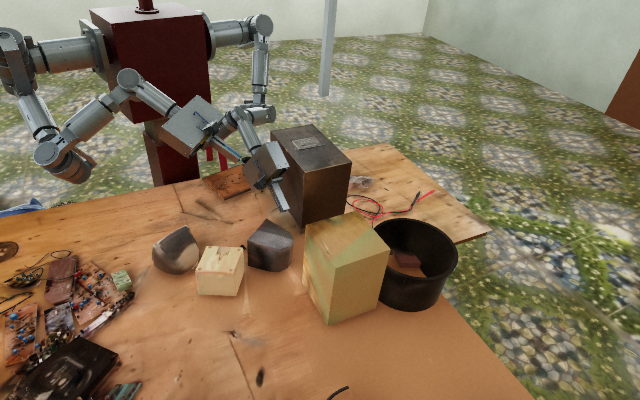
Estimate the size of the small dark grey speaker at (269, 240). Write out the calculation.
Real size ≈ 13.4 cm
Endpoints: (266, 270), (272, 222)
Size in the image = √((272 − 266)² + (270 − 222)²) = 48 px
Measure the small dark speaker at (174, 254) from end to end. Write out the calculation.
Real size ≈ 12.9 cm
Endpoints: (155, 266), (196, 242)
Size in the image = √((196 − 155)² + (266 − 242)²) = 48 px
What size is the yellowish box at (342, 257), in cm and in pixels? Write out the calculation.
Real size ≈ 25.8 cm
Endpoints: (328, 218), (363, 312)
Size in the image = √((363 − 328)² + (312 − 218)²) = 100 px
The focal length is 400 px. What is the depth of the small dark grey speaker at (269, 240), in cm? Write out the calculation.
Depth = focal length × real size / size in the image = 400 × 13.4 / 48 = 111.7 cm
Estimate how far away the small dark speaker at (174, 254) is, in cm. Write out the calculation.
Depth = focal length × real size / size in the image = 400 × 12.9 / 48 = 107.5 cm
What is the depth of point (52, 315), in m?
0.928
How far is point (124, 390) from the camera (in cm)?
80.3
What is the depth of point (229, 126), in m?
1.133
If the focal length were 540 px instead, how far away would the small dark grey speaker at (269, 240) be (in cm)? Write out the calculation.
Depth = focal length × real size / size in the image = 540 × 13.4 / 48 = 150.8 cm
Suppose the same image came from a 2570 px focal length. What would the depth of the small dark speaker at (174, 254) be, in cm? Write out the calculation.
Depth = focal length × real size / size in the image = 2570 × 12.9 / 48 = 690.7 cm
